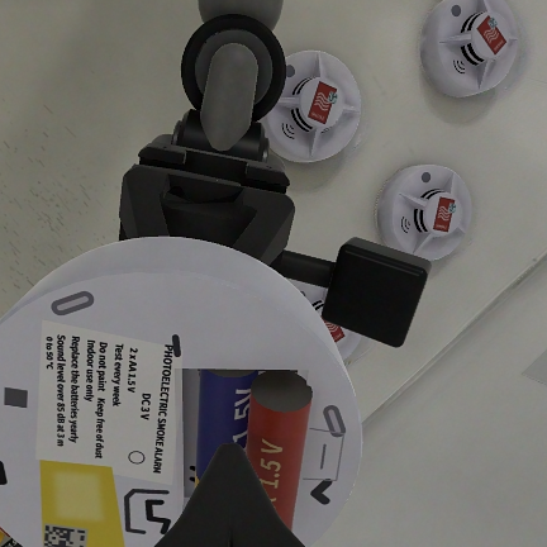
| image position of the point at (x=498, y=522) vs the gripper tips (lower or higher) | Lower. |
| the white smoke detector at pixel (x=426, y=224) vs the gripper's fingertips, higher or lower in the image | Higher. |
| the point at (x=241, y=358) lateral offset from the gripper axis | Right: 3 millimeters. |
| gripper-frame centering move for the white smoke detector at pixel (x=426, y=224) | Right: 185 millimeters / down: 56 millimeters. |
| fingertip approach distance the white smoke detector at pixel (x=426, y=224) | 380 millimeters. |
